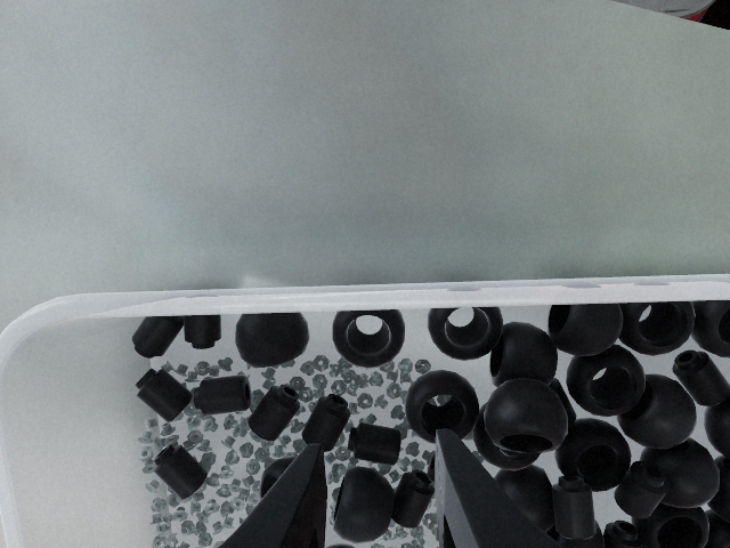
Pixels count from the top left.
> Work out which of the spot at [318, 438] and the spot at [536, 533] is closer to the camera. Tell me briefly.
Closer: the spot at [536, 533]
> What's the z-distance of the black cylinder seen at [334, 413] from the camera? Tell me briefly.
Roughly 13.4 cm from the viewpoint.
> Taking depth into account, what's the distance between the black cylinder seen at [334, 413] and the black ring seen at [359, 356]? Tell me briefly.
It comes to 1.6 cm.
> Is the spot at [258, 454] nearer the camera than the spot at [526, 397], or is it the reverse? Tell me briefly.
The nearer one is the spot at [526, 397].
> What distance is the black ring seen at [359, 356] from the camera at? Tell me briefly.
Estimated at 13.1 cm.
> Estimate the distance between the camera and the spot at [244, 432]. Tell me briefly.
The depth is 14.7 cm.
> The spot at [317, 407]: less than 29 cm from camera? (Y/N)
Y
